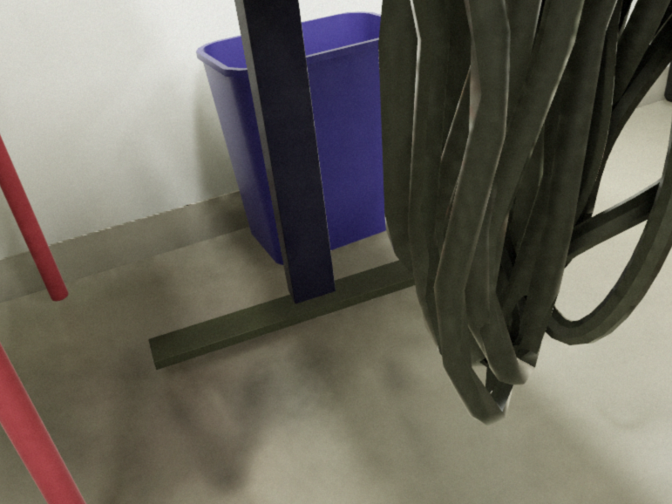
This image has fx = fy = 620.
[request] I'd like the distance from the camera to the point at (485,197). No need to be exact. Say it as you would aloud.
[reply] nine centimetres
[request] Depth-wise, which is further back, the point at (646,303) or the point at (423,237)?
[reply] the point at (646,303)
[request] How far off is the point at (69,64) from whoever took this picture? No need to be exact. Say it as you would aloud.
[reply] one hundred twenty centimetres
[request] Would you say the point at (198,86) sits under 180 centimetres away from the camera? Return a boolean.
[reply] true
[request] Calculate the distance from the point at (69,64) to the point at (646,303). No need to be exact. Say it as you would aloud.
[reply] one hundred nineteen centimetres
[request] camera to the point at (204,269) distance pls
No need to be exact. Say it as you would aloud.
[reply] one hundred thirty-nine centimetres
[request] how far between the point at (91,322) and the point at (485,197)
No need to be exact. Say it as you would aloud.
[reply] one hundred twenty-nine centimetres
